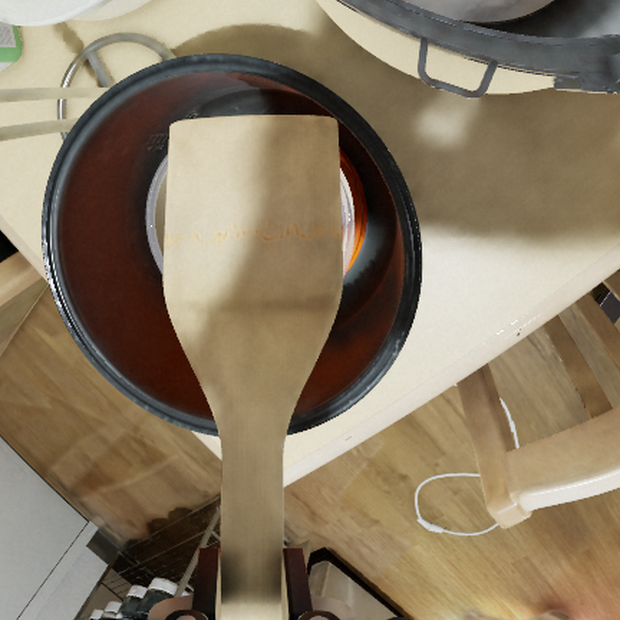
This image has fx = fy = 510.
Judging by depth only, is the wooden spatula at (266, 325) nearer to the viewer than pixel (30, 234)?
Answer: Yes.
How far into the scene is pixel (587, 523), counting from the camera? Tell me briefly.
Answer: Around 1388 mm.
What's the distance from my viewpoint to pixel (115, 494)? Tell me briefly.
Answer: It's about 1716 mm away.
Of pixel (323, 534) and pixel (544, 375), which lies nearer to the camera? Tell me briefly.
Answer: Pixel (544, 375).
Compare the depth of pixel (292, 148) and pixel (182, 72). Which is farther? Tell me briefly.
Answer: Pixel (182, 72), it's more distant.
